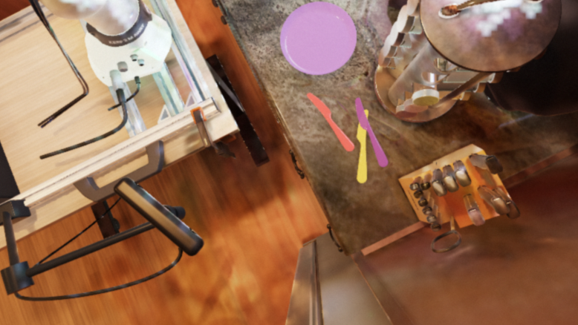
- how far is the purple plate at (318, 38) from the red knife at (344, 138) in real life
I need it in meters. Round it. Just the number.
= 0.26
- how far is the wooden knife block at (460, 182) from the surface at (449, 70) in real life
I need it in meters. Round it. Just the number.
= 0.18
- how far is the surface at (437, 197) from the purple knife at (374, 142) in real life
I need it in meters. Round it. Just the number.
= 0.19
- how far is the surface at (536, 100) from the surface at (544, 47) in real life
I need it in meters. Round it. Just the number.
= 0.25
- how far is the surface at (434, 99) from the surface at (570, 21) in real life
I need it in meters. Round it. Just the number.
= 0.25
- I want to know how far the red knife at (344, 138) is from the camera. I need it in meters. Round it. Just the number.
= 0.78
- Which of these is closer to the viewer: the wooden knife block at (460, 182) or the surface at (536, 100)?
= wooden knife block at (460, 182)
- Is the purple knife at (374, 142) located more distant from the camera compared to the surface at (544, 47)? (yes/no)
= Yes
